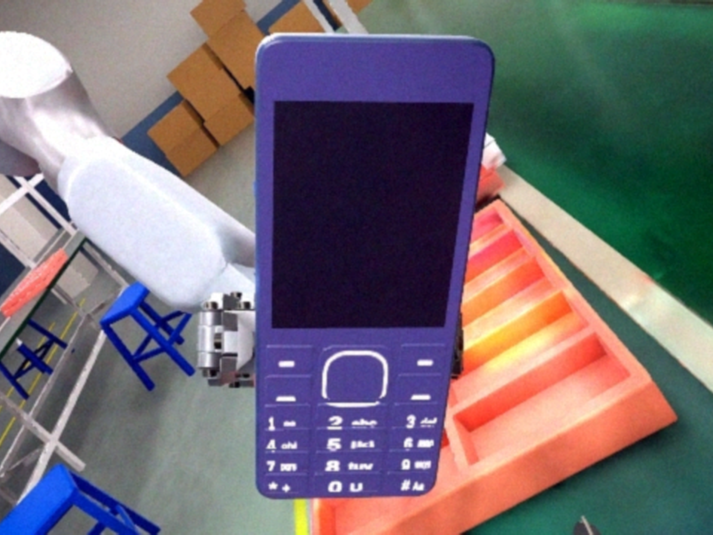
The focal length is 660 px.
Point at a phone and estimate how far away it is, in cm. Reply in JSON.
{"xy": [367, 135], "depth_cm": 15.4}
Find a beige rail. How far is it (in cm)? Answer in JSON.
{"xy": [666, 323], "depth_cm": 55.4}
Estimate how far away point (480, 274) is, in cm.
76.8
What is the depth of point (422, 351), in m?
0.178
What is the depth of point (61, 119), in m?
0.553
